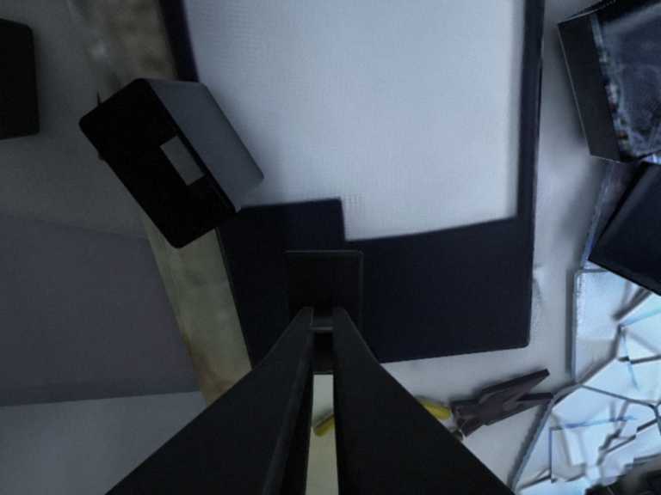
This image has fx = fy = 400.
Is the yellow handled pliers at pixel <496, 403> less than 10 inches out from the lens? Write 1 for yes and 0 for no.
1
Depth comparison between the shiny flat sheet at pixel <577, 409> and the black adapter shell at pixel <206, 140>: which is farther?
the shiny flat sheet
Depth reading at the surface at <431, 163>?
6.3 inches
